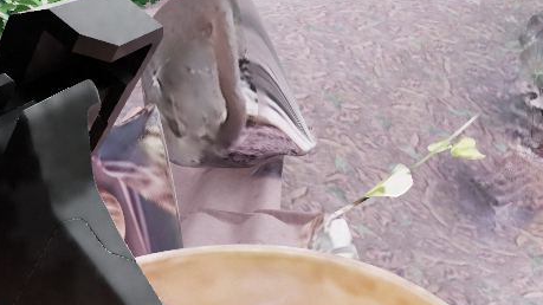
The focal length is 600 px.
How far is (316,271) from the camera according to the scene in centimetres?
24.3

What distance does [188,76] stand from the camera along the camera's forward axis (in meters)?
0.71

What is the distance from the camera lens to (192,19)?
2.298ft

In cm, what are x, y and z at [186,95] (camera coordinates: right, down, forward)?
(-10.2, -6.7, 71.0)

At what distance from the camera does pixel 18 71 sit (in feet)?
0.54

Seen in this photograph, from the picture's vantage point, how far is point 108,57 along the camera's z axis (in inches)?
6.34

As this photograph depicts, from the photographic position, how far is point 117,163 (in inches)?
17.00

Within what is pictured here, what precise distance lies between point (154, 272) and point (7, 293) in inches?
4.16

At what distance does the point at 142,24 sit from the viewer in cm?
17.6

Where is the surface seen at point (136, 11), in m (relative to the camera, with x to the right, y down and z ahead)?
(-0.040, -0.042, 0.179)

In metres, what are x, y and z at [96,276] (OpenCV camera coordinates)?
(-0.038, 0.027, 0.127)

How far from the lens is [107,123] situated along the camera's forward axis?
20.2 centimetres

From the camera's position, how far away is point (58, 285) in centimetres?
13.4
